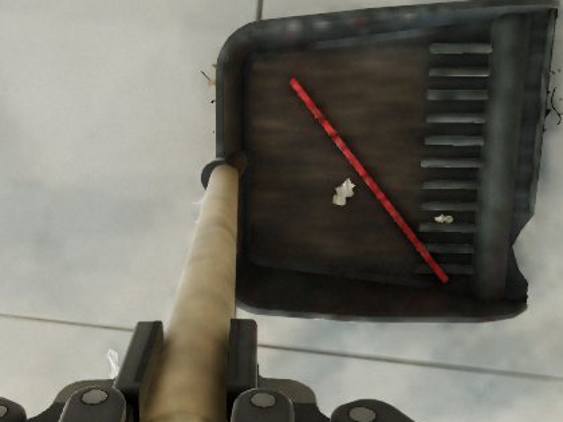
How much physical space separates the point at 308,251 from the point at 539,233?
0.21 meters

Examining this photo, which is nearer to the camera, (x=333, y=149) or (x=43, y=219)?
(x=333, y=149)

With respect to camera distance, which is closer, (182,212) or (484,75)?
(484,75)

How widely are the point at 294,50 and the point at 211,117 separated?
101 millimetres

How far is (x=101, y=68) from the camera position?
1.721 ft

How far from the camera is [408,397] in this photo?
604 mm

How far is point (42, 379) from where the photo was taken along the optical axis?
1.973 feet

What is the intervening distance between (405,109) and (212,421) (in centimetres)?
41.6

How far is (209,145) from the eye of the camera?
0.54m

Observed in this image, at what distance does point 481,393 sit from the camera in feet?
1.98

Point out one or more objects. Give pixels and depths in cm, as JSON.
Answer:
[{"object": "dark grey dustpan", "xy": [471, 142], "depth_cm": 50.2}, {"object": "red straw", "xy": [428, 259], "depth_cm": 51.9}]

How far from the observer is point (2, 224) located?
560 mm

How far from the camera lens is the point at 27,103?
0.53 m

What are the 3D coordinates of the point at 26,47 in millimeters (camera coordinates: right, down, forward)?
(-234, -150, 519)

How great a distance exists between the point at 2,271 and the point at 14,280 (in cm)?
1.5

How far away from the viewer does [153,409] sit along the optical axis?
12.1 centimetres

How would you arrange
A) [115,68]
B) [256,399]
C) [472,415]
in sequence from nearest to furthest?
[256,399], [115,68], [472,415]

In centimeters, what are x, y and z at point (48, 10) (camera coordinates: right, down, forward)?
(-20.9, -18.1, 51.1)
